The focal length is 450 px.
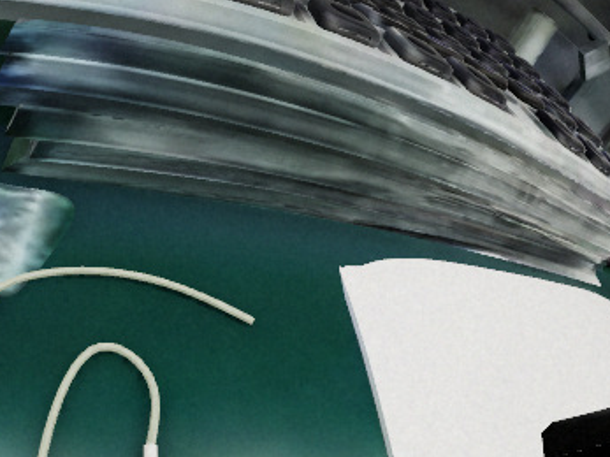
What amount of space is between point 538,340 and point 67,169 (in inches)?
13.98

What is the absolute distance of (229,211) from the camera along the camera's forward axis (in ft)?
0.881

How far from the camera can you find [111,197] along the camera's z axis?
0.236 meters

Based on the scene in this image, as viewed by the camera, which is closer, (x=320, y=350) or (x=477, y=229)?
(x=320, y=350)

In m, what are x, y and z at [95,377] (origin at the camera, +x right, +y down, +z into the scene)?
(-0.085, 0.059, 0.162)

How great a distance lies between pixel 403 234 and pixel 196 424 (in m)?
0.217

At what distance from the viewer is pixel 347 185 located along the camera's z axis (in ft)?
0.941

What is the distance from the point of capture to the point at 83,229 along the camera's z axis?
0.696ft

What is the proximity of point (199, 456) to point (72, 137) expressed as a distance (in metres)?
0.171

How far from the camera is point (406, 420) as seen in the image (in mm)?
213

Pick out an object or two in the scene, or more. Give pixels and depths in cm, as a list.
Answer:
- tray (134, 134): 22.6 cm

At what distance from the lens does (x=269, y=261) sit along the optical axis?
0.254m

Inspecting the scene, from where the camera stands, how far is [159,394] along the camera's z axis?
0.170 meters

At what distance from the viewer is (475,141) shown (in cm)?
30.0

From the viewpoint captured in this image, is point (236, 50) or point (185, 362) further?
point (236, 50)

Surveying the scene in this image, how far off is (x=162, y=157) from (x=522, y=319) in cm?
29.0

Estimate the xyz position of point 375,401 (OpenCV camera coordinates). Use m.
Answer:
(0.037, 0.086, 0.215)

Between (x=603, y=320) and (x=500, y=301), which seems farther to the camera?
(x=603, y=320)
